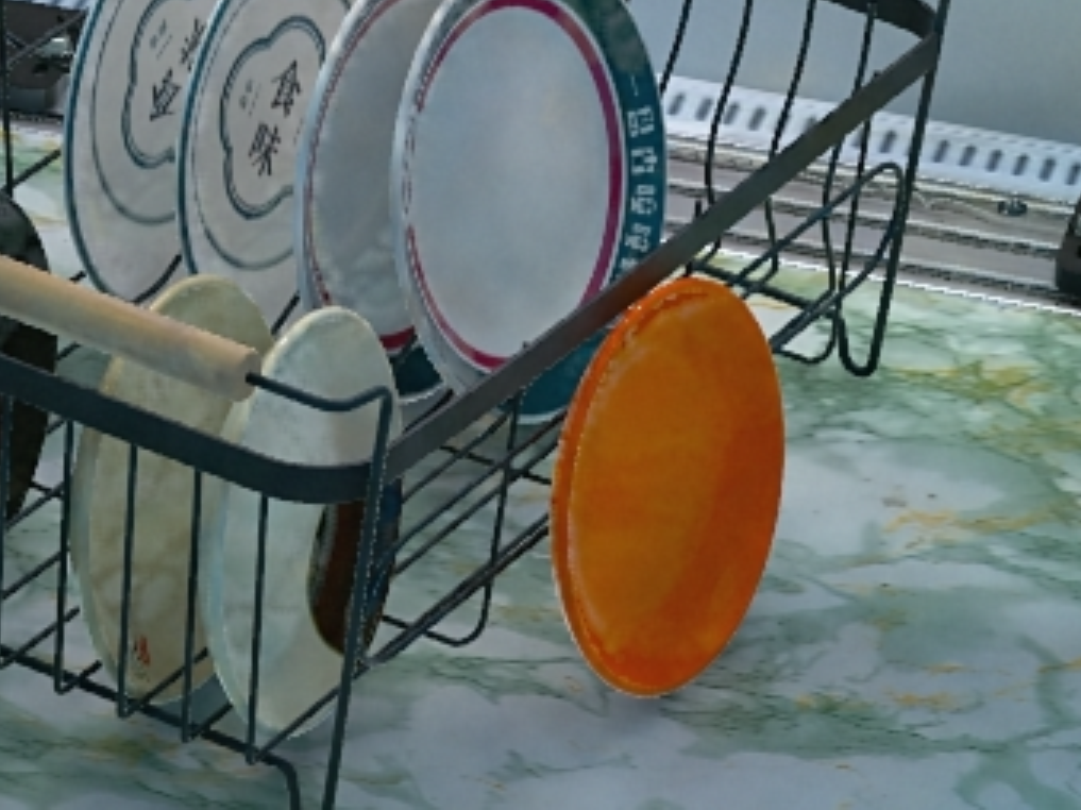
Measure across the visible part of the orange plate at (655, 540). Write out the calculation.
True size ≈ 15.0 cm
Opposite edges: (640, 697), (692, 277)
Apparent size = sqrt((692 - 640)^2 + (697 - 277)^2) = 423 px
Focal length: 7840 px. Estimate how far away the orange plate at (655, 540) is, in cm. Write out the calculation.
Distance from the camera = focal length * true size / apparent size = 7840 * 15.0 / 423 = 278.0 cm
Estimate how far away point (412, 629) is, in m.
2.78
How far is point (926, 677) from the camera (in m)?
2.83
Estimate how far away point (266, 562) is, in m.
2.73
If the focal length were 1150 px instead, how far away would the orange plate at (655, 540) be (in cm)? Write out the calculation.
Distance from the camera = focal length * true size / apparent size = 1150 * 15.0 / 423 = 40.8 cm
